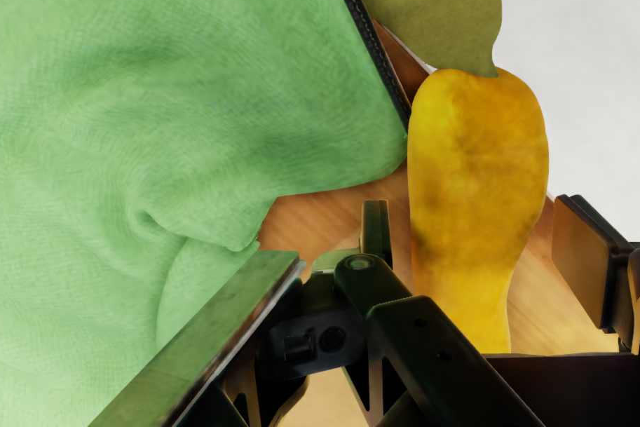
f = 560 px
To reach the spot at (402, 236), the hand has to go left.
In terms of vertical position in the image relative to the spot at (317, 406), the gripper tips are further up.
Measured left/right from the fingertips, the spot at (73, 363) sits 13.4 centimetres left.
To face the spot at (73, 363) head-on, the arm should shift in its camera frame down.
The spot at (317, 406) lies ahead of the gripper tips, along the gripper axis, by 1.4 centimetres.
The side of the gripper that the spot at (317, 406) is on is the left.
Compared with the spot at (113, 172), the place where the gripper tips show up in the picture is lower.
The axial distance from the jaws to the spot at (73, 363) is 0.9 centimetres.
